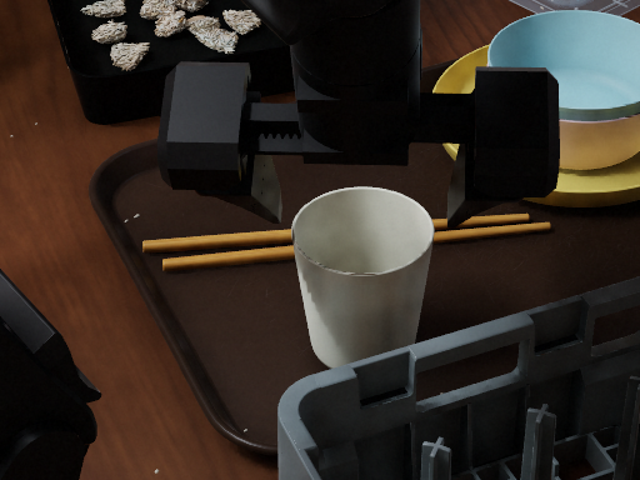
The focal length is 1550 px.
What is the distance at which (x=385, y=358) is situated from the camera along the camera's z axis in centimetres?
72.8

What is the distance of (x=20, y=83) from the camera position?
3.634 ft

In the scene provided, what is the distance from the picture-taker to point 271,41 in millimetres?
1138

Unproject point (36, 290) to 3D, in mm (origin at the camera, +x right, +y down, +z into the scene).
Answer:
(-169, 30, 927)

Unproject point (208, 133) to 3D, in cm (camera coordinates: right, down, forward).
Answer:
(-5.2, -5.0, 72.0)

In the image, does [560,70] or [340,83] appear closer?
[340,83]

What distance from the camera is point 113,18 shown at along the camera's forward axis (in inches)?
46.01

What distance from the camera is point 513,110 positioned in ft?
2.354

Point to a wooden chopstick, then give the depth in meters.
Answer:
(236,241), 0.943 meters

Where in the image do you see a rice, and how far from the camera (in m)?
[191, 25], 1.136 m

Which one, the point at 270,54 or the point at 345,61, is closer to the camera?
the point at 345,61

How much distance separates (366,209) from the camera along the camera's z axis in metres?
0.856

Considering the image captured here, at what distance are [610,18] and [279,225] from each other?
0.269m

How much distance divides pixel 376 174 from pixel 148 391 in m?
0.234

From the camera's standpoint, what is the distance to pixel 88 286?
92.8 cm

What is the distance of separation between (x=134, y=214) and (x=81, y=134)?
0.351 ft

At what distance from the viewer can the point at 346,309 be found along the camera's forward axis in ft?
2.662

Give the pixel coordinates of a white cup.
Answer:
(338, 241)

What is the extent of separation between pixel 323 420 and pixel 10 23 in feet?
1.847

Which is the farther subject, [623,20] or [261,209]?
[623,20]
